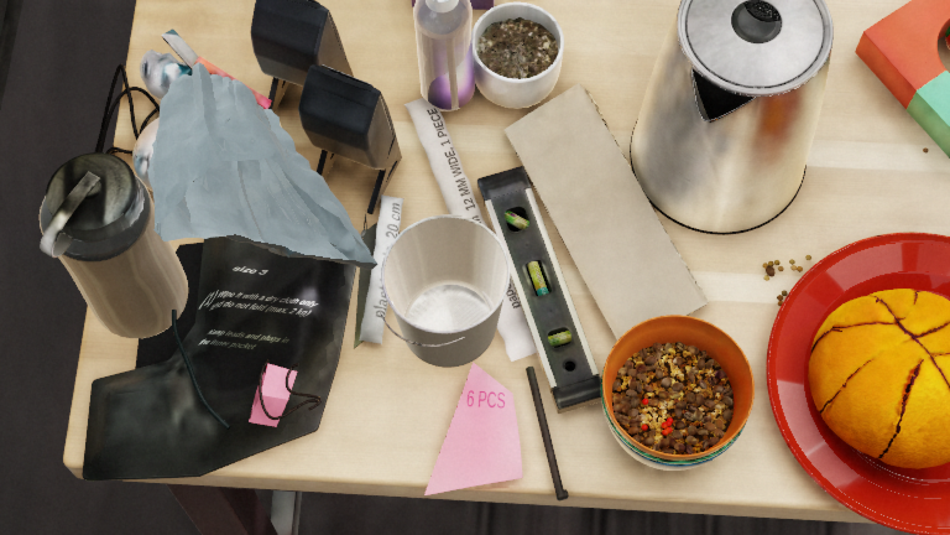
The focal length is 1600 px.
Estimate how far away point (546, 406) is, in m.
1.32
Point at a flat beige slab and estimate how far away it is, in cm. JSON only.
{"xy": [570, 136], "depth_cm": 139.6}
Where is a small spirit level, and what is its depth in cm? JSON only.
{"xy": [507, 192], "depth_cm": 137.5}
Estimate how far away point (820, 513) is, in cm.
129.5
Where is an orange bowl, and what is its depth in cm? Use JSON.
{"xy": [698, 387], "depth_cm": 128.7}
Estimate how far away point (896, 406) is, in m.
1.21
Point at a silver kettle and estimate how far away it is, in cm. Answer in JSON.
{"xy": [720, 149], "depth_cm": 125.2}
